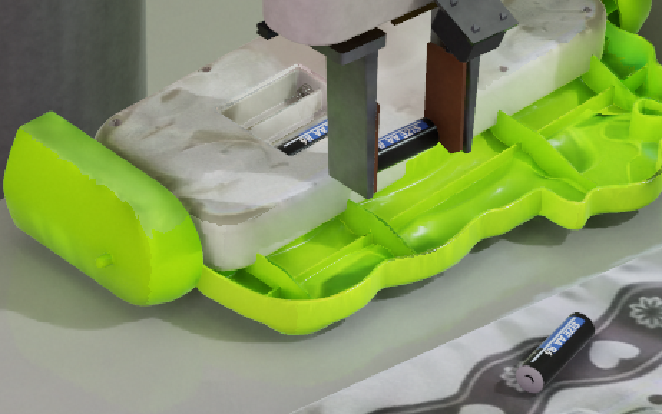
Input: For the log: distance between the spot at (89, 350) and the aa battery @ (563, 335)? No need to be exact. Write numbers in words.
Output: Twenty-one centimetres
Input: Camera-to-aa battery @ (563, 335) range? No need to be exact. Write numbers in words.
Output: Two hundred forty-seven centimetres
Input: distance camera the spot at (271, 178)
No need to be exact. Write numbers in words.
Output: Two hundred fifty-one centimetres
Input: Compute the norm of the vector from the spot at (325, 366) to the spot at (252, 251). No need to be exact. Write numbers in words.
Output: Seven centimetres
Input: Along the viewing direction, how far away is the spot at (9, 388)? No need to be exact. Write numbers in words.
Output: Two hundred forty-five centimetres
Input: Find the distance between the spot at (252, 251) and the camera. No need to be exact. Write numbers in words.
Output: Two hundred fifty centimetres
Input: Report the depth value at the spot at (89, 350). No need to be exact. Write numbers in words.
Output: Two hundred forty-eight centimetres
Input: Find the distance between the spot at (325, 366) and the camera. No need to be exact. Write numbers in words.
Output: Two hundred forty-seven centimetres
